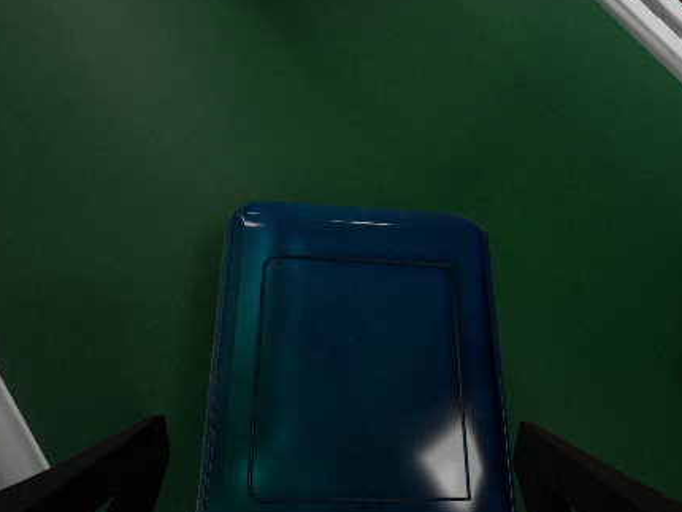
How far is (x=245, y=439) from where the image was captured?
11.2cm

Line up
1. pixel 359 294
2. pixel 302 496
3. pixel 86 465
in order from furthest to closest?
pixel 359 294
pixel 302 496
pixel 86 465

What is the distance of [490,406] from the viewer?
4.89 inches

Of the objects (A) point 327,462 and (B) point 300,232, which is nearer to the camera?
(A) point 327,462

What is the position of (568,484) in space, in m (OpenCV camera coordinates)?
(0.045, 0.046, 0.084)

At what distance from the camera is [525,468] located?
10.2 centimetres

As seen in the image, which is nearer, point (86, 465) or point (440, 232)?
point (86, 465)

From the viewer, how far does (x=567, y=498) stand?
0.276 ft

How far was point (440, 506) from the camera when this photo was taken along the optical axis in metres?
0.113

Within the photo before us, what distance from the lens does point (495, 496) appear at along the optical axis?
0.116 m

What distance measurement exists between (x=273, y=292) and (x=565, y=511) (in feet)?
0.297

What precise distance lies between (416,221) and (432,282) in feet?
0.072

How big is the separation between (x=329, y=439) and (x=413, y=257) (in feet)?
0.200

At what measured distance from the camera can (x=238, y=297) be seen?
0.411ft

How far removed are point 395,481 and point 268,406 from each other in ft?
0.132

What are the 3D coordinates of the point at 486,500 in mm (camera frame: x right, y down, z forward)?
(40, 68, 115)

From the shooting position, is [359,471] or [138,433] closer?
[138,433]

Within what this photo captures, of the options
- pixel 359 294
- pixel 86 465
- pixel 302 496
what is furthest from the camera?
pixel 359 294

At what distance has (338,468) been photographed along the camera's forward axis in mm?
113

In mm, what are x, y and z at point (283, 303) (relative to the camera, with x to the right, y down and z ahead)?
(-18, 15, 127)

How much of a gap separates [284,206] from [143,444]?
0.079 metres

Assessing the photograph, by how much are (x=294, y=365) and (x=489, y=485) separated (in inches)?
2.52

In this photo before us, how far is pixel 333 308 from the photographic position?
0.128 metres
